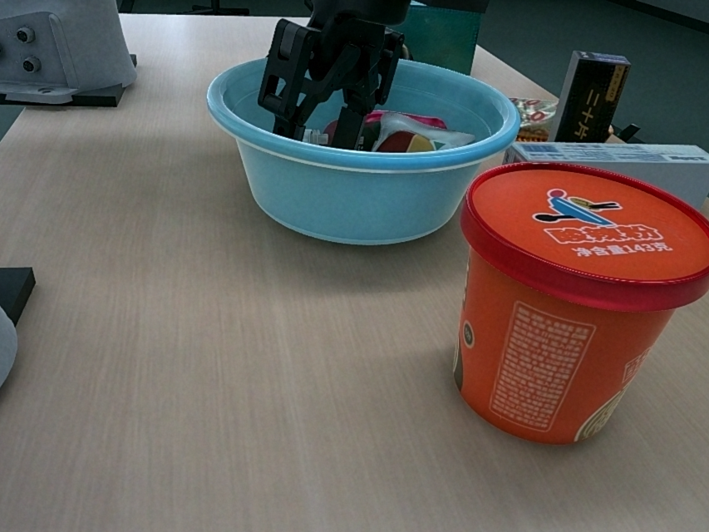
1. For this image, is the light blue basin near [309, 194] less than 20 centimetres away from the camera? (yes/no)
No
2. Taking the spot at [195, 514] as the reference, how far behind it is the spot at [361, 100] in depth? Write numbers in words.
Twenty-three centimetres
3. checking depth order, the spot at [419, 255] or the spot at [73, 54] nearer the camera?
The spot at [419, 255]
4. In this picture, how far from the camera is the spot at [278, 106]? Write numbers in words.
Thirty-nine centimetres
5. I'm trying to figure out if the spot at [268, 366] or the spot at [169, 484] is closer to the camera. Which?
The spot at [169, 484]
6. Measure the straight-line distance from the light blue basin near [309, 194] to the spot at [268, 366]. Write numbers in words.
Thirteen centimetres
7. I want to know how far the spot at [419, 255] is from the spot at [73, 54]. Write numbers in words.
Forty-four centimetres
